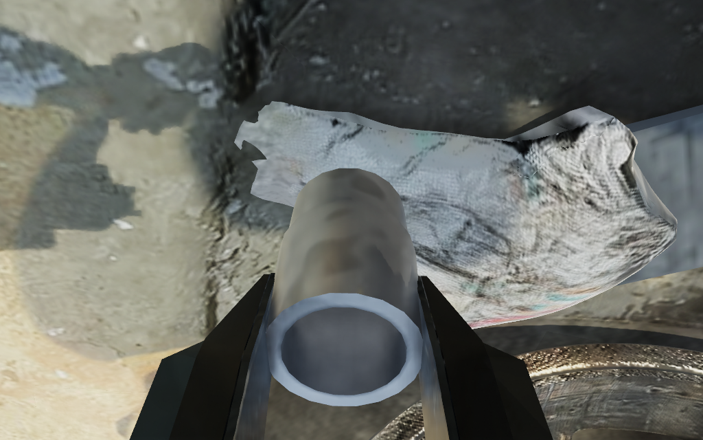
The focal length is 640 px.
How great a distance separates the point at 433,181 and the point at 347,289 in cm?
25.6

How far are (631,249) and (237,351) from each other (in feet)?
1.005

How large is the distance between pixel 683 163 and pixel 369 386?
309 millimetres

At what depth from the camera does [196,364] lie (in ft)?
0.289

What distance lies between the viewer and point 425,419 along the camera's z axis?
0.101 metres

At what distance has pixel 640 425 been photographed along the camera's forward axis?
1.518 feet

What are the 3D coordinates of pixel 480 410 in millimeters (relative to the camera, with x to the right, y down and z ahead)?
(16, 24, 80)

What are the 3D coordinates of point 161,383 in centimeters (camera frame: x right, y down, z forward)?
(-2.5, 2.2, 8.5)

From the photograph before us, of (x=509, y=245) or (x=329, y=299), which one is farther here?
(x=509, y=245)

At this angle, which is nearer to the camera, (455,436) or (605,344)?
(455,436)

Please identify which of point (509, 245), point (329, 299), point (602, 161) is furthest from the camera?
point (509, 245)

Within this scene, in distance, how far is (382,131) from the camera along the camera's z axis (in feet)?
1.117

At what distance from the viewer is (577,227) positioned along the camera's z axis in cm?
33.6

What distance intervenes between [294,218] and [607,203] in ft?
0.818

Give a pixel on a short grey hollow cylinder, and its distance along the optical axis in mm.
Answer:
[327,297], 100 mm

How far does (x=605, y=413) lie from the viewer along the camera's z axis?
1.501 feet

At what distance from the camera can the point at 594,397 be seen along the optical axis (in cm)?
44.8

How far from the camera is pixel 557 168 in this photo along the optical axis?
333 mm
